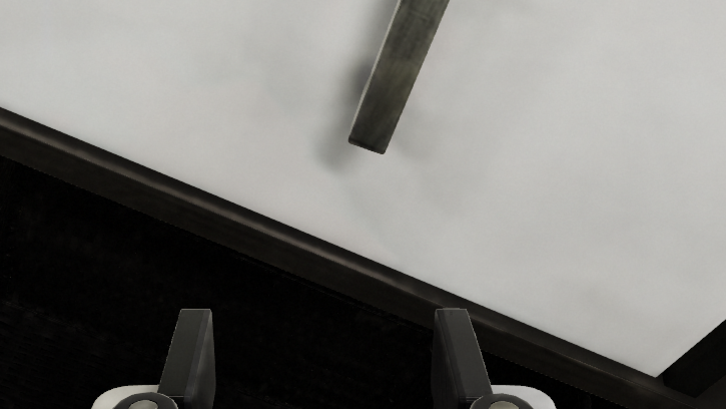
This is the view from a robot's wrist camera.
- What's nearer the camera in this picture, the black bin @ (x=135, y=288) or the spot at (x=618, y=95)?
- The spot at (x=618, y=95).
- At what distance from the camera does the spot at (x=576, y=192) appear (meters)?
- 0.320 m.
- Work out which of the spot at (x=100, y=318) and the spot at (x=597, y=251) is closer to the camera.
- The spot at (x=597, y=251).
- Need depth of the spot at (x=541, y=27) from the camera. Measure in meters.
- 0.279 m.
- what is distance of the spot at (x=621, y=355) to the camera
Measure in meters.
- 0.373 m.
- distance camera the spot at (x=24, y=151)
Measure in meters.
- 0.334 m.
